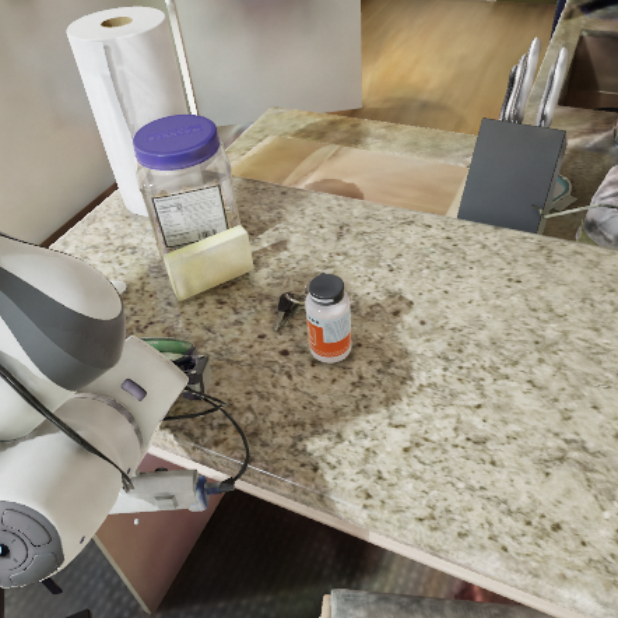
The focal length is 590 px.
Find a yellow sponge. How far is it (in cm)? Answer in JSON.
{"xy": [224, 255], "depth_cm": 80.5}
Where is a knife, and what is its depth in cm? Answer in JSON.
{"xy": [520, 97], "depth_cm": 88.8}
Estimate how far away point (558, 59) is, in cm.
86.8
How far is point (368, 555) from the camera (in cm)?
150.1
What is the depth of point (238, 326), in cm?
76.8
